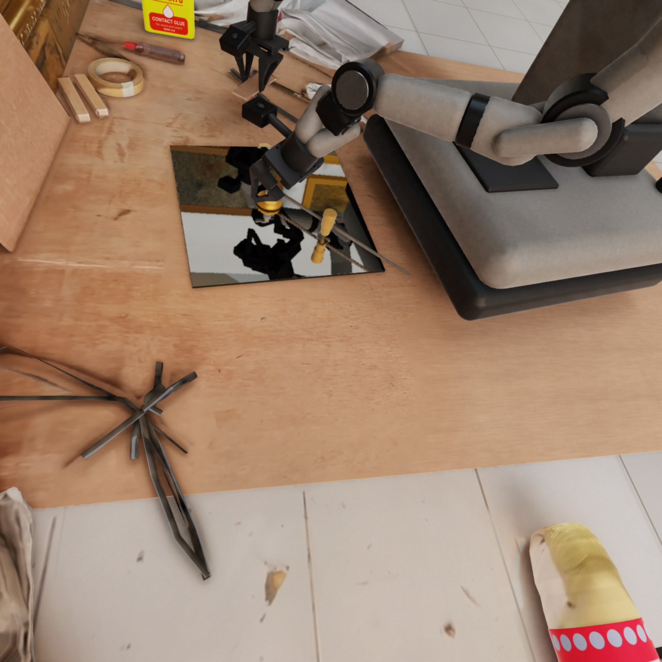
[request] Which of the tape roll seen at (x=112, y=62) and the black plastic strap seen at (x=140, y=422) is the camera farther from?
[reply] The tape roll is further.
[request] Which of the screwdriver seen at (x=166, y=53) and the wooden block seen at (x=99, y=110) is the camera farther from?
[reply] The screwdriver is further.
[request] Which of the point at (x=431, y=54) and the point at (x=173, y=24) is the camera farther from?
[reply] The point at (x=431, y=54) is further.
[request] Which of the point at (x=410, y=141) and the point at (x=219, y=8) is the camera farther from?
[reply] The point at (x=219, y=8) is further.
